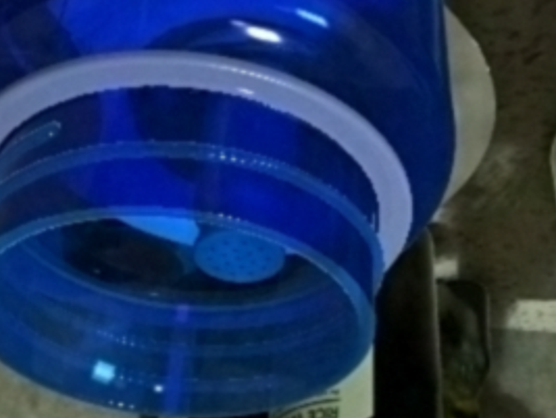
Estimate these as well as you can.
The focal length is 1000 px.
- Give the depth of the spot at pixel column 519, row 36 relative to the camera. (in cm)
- 48.0 centimeters
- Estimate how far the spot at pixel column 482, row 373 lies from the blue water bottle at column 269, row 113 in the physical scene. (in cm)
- 51.2 centimeters
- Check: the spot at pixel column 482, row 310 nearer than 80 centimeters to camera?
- yes
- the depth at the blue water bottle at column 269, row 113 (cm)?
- 14.6 centimeters
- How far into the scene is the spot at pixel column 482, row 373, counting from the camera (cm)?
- 62.8 centimeters
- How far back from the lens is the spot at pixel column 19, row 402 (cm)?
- 65.5 centimeters
